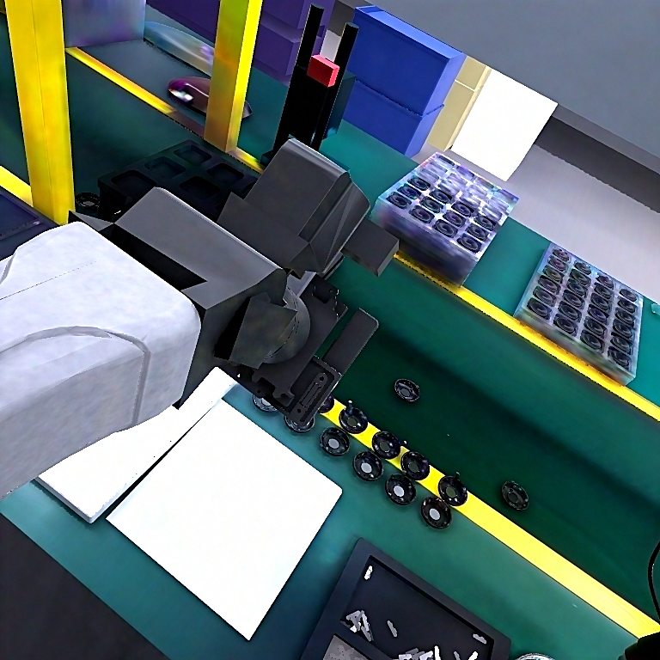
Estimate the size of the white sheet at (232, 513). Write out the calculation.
Physical span ≈ 20.0 cm
Edge pixels: (177, 579), (288, 448)
Span in pixels = √((288 − 177)² + (579 − 448)²) = 172 px
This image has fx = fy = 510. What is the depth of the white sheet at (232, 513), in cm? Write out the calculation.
Depth = focal length × physical span / span in pixels = 510 × 20.0 / 172 = 59.3 cm
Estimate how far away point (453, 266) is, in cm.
103.6
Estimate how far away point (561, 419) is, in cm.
88.2
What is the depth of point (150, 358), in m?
0.17
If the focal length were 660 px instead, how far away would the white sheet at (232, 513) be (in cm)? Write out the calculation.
Depth = focal length × physical span / span in pixels = 660 × 20.0 / 172 = 76.7 cm
